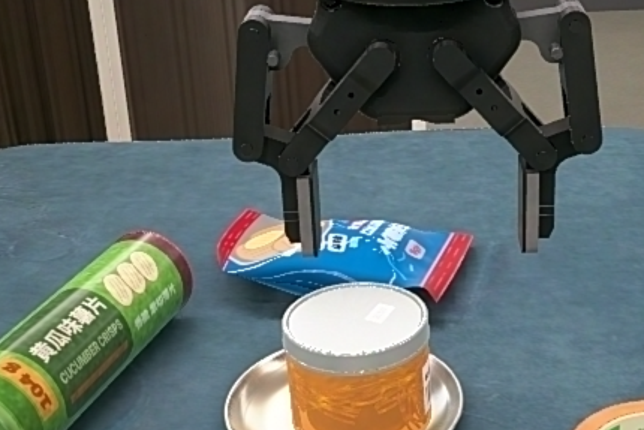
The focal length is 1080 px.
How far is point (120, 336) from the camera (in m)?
0.668
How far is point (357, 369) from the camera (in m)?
0.585
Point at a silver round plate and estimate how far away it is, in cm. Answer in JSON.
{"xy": [255, 412], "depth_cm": 65.3}
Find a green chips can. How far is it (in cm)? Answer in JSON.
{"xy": [123, 301], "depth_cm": 68.3}
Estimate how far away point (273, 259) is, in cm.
76.6
